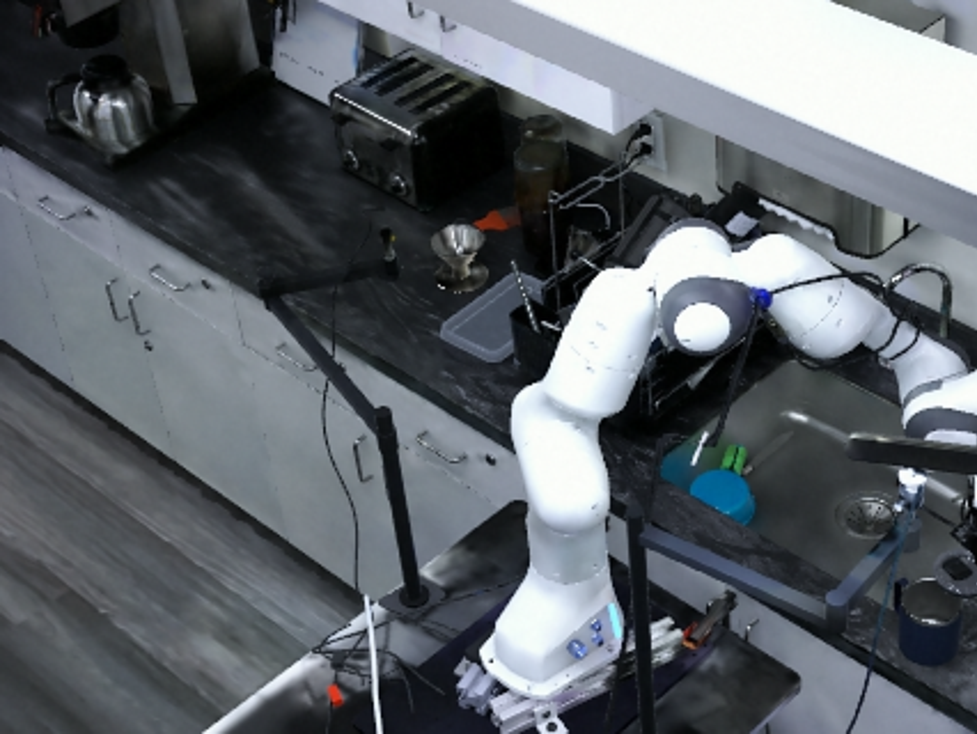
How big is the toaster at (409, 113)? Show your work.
Real span ~ 32.1 cm
Edges: (381, 62), (455, 197)
Apparent span = sqrt((455 - 381)**2 + (197 - 62)**2) = 154 px
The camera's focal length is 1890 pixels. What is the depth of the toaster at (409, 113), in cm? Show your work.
Distance from the camera = focal length * real span / apparent span = 1890 * 32.1 / 154 = 394.0 cm
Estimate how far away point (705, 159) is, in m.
3.45
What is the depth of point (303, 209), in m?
3.76
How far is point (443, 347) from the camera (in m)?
3.40
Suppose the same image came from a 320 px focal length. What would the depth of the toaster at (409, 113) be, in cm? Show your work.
Distance from the camera = focal length * real span / apparent span = 320 * 32.1 / 154 = 66.7 cm
